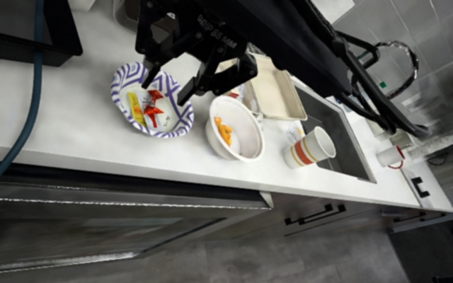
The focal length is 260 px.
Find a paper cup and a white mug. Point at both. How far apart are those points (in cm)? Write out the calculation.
Paper cup: at (301, 151), depth ≈ 65.6 cm
White mug: at (395, 157), depth ≈ 135.0 cm
Offset across the image ≈ 70.1 cm
Depth offset = 135.0 - 65.6 = 69.4 cm
Total distance = sqrt(offset across the image^2 + depth offset^2) = sqrt(70.1^2 + 69.4^2) = 98.6 cm
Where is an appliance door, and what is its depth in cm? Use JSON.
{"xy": [33, 201], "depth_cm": 32.7}
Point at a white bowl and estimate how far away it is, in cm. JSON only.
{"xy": [250, 133], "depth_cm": 58.1}
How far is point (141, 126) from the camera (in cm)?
38.2
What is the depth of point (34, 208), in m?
0.346
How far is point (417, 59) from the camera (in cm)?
95.5
